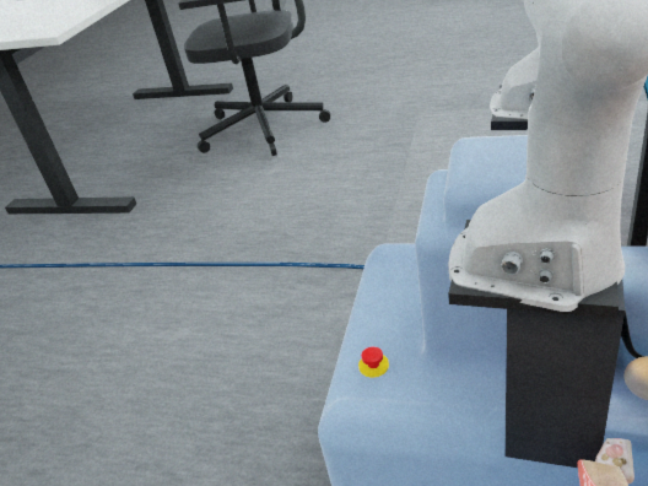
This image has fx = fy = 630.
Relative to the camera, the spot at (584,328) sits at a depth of 0.79 m.
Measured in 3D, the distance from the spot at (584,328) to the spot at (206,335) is 1.33 m.
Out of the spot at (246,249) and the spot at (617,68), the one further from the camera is the spot at (246,249).
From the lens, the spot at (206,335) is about 1.91 m away.
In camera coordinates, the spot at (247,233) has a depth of 2.34 m.
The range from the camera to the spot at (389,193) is 2.41 m.
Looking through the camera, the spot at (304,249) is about 2.19 m away.
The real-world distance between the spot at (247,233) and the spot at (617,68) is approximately 1.88 m.
